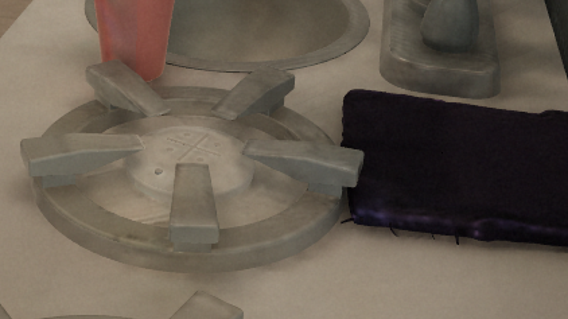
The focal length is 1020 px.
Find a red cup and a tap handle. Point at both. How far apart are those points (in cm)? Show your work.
Red cup: pixel (139, 23), depth ~ 48.1 cm
Tap handle: pixel (446, 30), depth ~ 51.0 cm
Difference across the image ~ 15.2 cm
Depth difference = 51.0 - 48.1 = 2.9 cm
Distance = sqrt(difference across the image**2 + depth difference**2) = sqrt(15.2**2 + 2.9**2) = 15.5 cm
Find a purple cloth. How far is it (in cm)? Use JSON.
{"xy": [469, 201], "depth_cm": 40.9}
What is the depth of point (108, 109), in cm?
46.0
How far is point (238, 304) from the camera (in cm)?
36.1
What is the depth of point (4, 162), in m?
0.436
